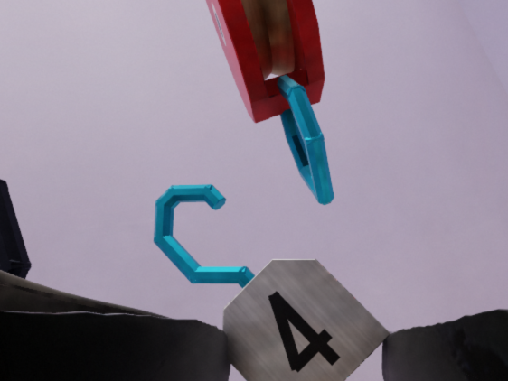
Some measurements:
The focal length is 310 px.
Which gripper-frame move puts the fingers right at the single block seen at (283, 35)?
[1] left: 0.6 cm / up: 6.9 cm / forward: 2.7 cm
[2] left: 0.6 cm / down: 6.9 cm / forward: 2.7 cm
1
